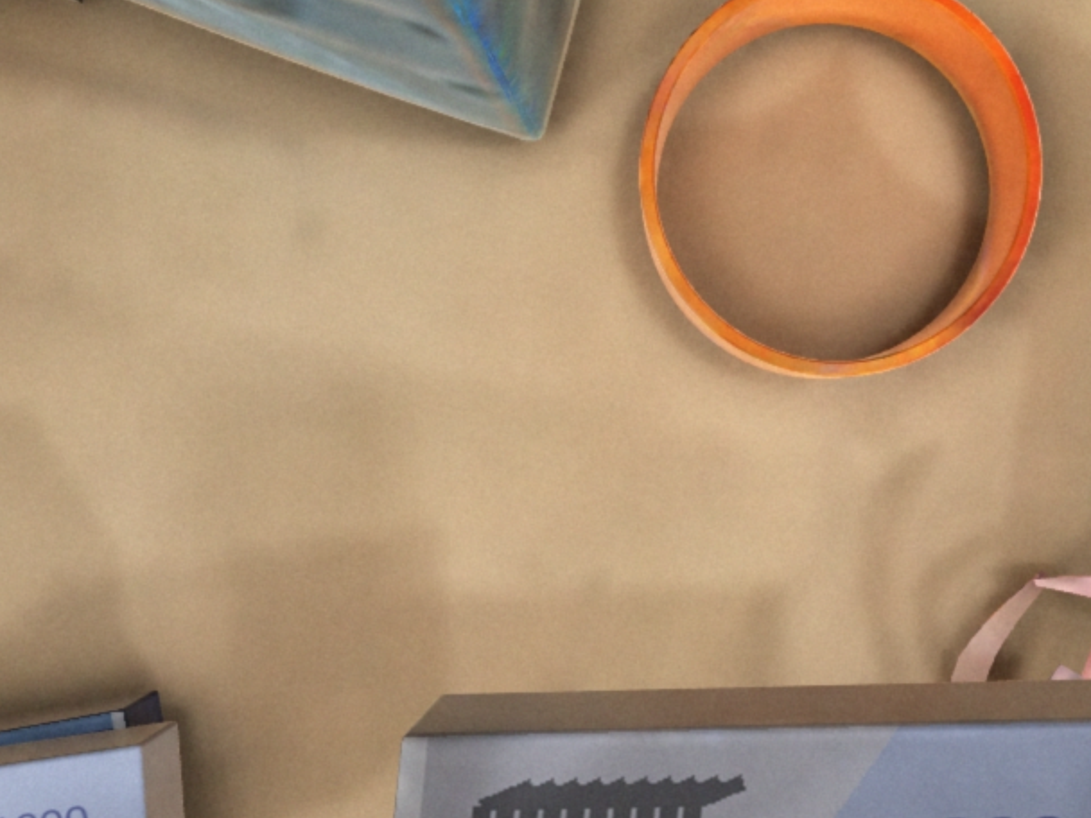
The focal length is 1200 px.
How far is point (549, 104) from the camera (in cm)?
18.0
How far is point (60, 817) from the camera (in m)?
0.168
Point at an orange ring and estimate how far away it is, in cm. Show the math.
Pixel: (1012, 219)
Edges: (638, 171), (1042, 171)
Apparent size = 1042 - 638 = 404 px
True size ≈ 5.6 cm
Distance = focal length * true size / apparent size = 1200 * 5.6 / 404 = 16.6 cm
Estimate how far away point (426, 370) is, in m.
0.189
